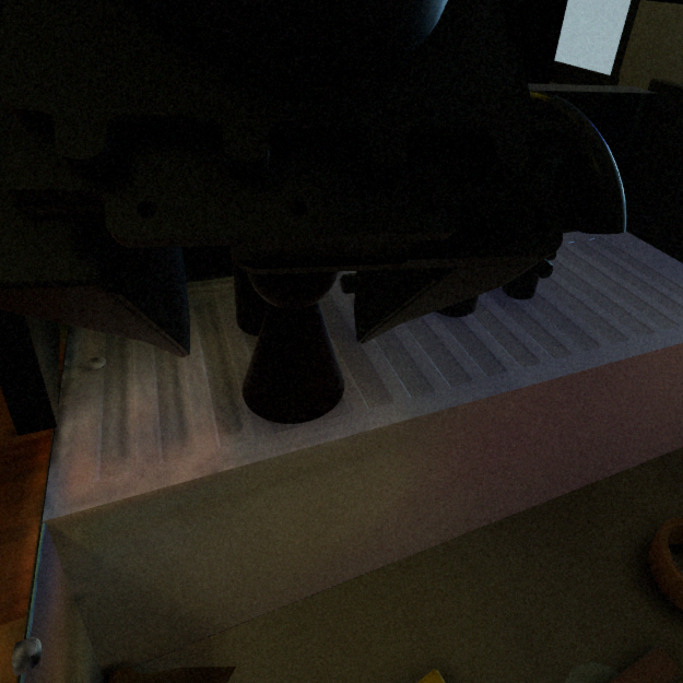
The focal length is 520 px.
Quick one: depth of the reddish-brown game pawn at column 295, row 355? approx. 0.183 meters
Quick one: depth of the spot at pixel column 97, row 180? approx. 0.070 meters
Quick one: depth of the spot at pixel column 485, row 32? approx. 0.078 meters
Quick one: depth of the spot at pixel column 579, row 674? approx. 0.219 meters
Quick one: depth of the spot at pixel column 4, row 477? approx. 0.178 meters
